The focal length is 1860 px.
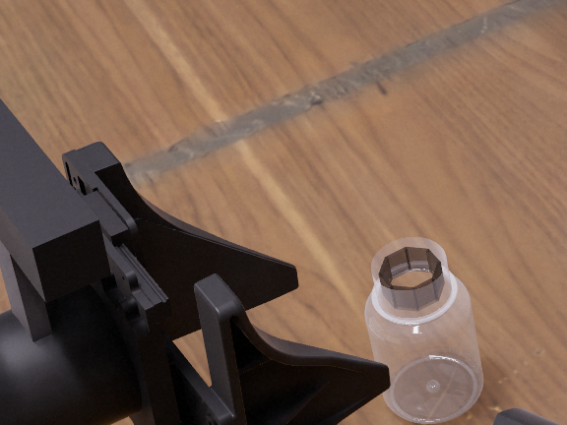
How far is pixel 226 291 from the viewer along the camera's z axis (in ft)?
2.20

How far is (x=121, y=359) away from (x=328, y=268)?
0.21 m

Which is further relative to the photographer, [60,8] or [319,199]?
[60,8]

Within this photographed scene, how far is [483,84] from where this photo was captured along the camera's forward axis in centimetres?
98.0

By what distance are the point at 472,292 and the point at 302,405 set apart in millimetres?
165

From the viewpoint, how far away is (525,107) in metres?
0.96

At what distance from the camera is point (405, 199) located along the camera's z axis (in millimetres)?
924

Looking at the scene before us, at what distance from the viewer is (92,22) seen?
108.5 cm

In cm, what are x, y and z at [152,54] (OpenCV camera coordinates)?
(-7.4, -8.9, 105.1)

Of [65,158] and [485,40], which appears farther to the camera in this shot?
[485,40]

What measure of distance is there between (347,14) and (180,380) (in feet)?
1.23

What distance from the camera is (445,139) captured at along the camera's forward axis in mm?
952

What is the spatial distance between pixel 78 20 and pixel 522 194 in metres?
0.31

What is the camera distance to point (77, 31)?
3.545 ft

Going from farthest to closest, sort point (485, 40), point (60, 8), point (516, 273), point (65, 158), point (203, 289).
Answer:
point (60, 8)
point (485, 40)
point (516, 273)
point (65, 158)
point (203, 289)

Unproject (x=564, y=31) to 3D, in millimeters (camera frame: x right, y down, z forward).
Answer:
(151, -97, 1001)

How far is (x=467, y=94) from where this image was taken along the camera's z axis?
97.6cm

